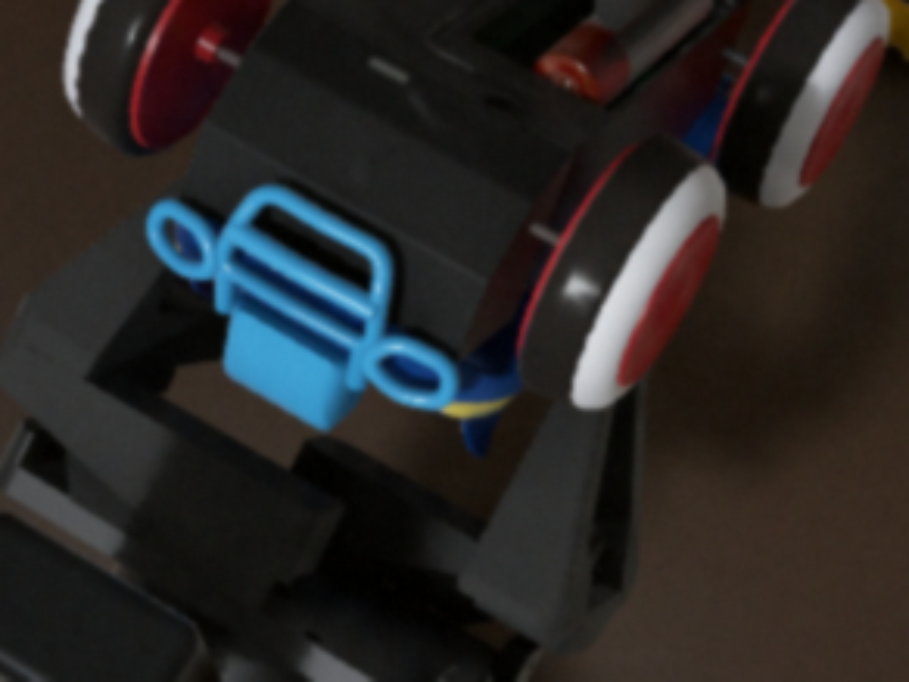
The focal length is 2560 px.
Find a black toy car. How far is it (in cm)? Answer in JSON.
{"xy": [312, 175], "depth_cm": 43.4}
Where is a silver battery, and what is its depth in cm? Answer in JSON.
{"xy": [627, 54], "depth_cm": 45.9}
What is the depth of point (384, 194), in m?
0.432
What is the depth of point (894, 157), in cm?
67.9
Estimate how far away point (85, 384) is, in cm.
48.3
